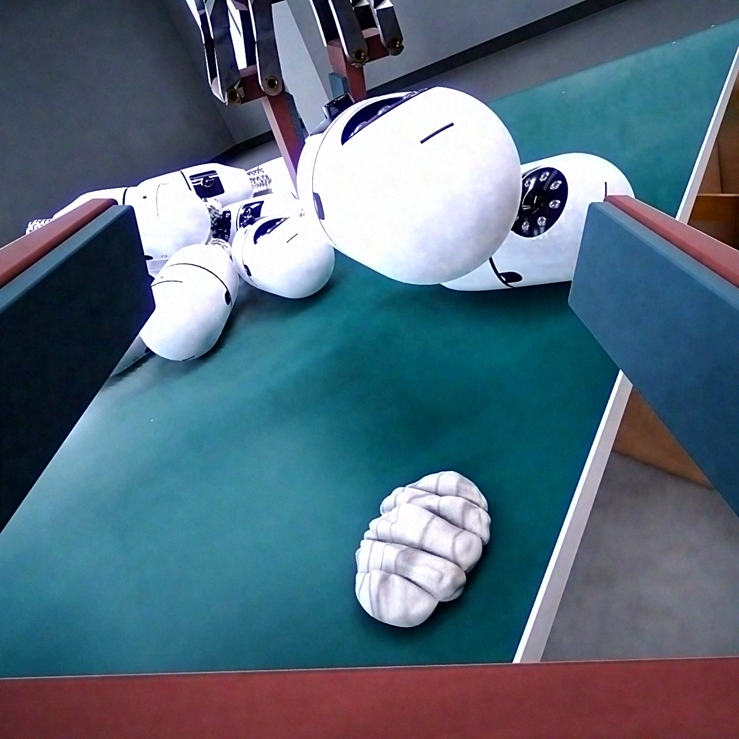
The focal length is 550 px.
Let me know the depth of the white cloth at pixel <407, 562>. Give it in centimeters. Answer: 17.3
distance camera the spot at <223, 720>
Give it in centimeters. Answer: 2.2
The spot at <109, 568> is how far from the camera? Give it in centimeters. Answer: 26.7
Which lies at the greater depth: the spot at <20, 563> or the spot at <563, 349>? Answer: spot at <20, 563>
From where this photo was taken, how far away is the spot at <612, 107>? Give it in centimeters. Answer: 53.6
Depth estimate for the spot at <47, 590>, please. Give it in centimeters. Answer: 27.4
